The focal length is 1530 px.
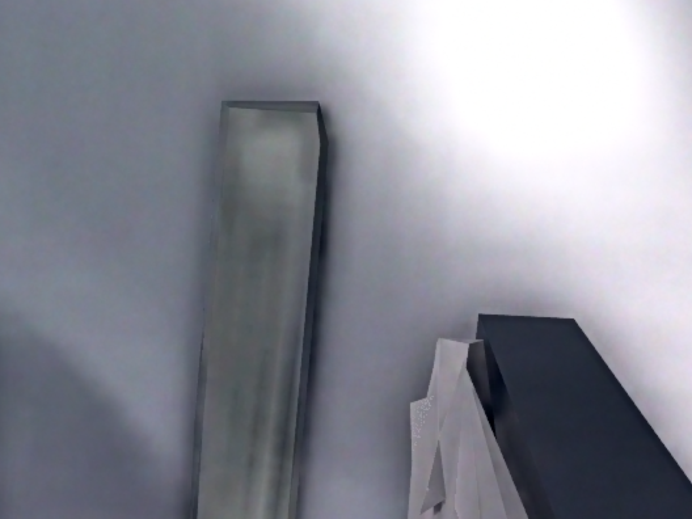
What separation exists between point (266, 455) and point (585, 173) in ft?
0.072

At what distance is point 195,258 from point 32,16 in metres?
0.015

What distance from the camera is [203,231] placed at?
0.078 metres

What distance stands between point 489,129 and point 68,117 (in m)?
0.021

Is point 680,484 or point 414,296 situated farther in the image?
point 414,296

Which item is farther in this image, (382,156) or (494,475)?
(382,156)

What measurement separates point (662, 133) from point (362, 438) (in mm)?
22

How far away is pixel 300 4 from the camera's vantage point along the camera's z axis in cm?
7.5

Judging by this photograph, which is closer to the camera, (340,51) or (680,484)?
(680,484)

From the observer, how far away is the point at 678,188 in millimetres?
79

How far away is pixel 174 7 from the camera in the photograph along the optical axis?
0.075 meters

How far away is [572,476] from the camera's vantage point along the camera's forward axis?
55mm

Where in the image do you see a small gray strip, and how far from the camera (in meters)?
(240, 342), 0.078 meters

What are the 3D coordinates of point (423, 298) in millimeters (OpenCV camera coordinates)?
(4, 2, 80)

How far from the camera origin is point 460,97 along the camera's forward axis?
0.253 feet

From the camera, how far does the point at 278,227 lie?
3.02 inches

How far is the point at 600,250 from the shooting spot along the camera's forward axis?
8.0cm

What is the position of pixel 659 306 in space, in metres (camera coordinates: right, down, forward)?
(0.016, 0.002, 0.081)
